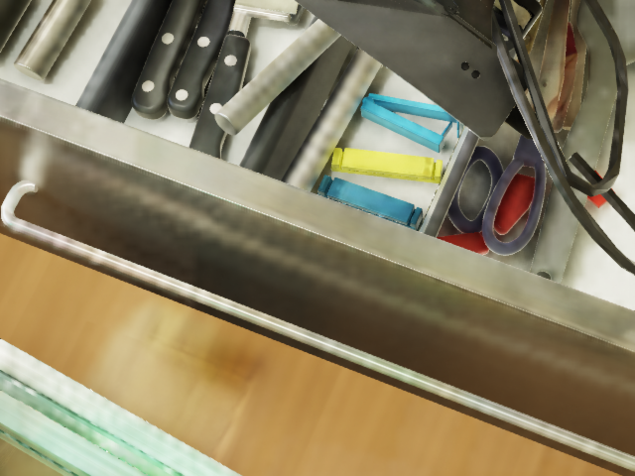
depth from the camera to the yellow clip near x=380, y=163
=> 42.2 inches
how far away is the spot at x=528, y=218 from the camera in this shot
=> 41.1 inches
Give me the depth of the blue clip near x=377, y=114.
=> 42.6 inches
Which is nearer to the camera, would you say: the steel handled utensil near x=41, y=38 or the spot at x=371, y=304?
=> the spot at x=371, y=304
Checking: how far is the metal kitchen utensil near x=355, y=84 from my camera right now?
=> 42.5 inches
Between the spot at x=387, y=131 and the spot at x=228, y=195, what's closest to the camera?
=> the spot at x=228, y=195
